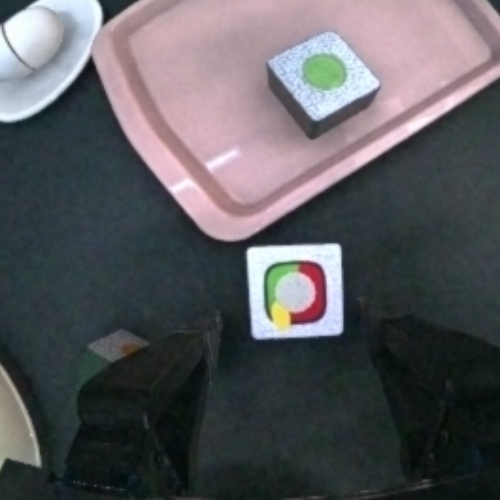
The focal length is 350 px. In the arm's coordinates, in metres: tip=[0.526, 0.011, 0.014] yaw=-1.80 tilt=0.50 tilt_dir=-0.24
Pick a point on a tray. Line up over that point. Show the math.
Tray: pixel (223, 168)
Where the gripper would land: (290, 307)
Gap right in the image ≈ -0.027 m
Gap up in the image ≈ 0.066 m
Image right, in the arm's axes = (cos(yaw), sin(yaw)) = (cos(-1.80), sin(-1.80)) = (-0.227, -0.974)
Image up, in the arm's axes = (-sin(yaw), cos(yaw)) = (0.974, -0.227)
Move = gap right × image right + gap up × image up = -0.027 × (-0.227, -0.974) + 0.066 × (0.974, -0.227) = (0.070, 0.011) m
Goal = tip + move = (0.526, 0.011) + (0.070, 0.011) = (0.596, 0.022) m
Distance to move = √(0.070² + 0.011²) = 0.071 m
Already lined up (within 0.02 m)? 0.071 ≥ 0.02, so no
